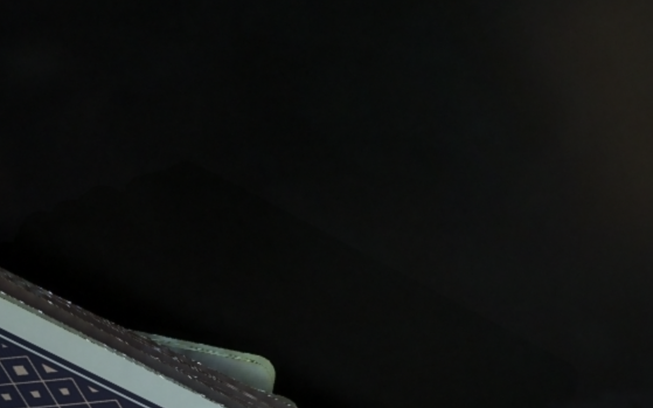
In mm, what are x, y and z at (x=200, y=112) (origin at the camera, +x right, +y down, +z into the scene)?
(-23, -17, 173)

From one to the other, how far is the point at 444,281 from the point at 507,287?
0.012 metres

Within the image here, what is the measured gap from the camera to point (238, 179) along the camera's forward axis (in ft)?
0.575

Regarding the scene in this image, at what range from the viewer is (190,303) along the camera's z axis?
7.06 inches

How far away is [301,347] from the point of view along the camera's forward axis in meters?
0.180

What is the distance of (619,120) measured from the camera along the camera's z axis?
0.170 meters

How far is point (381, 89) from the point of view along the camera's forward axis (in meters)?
0.171

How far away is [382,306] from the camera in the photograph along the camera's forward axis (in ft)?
0.584

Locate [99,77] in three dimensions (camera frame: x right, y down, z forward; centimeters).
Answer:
(-4.1, -2.3, 17.3)

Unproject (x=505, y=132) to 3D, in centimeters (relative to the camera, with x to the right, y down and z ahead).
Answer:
(3.3, -1.3, 17.2)

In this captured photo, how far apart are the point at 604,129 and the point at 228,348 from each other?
82mm

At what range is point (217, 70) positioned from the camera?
172 millimetres

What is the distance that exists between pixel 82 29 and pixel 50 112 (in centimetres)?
1.6

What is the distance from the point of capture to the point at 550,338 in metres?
0.178

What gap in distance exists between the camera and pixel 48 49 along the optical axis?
0.173 meters

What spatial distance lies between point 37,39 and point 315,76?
0.165 ft

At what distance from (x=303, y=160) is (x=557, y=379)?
0.064m

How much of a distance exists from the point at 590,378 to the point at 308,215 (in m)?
0.063
